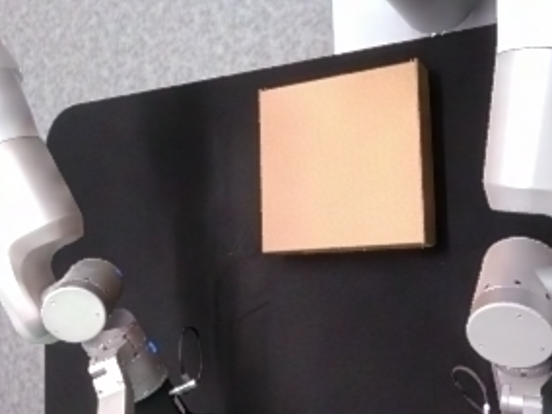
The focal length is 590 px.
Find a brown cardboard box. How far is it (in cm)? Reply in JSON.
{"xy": [335, 191], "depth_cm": 66.3}
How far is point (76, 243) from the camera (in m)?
0.887
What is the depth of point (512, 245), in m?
0.434
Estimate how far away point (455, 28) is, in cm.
116.6
